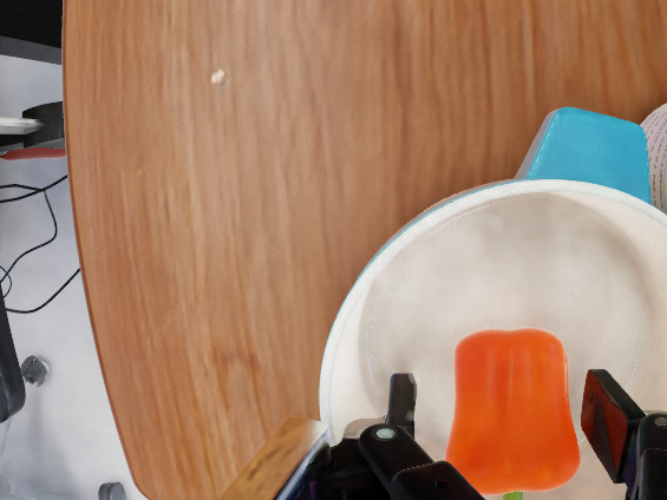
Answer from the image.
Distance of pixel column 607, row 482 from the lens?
15.5 centimeters
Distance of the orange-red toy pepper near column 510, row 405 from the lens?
14.4 centimeters
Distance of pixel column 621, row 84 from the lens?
16.1 centimeters
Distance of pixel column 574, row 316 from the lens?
17.5 centimeters
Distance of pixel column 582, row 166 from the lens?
11.6 centimeters
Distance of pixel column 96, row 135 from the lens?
19.8 centimeters
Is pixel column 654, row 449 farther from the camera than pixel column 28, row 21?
no
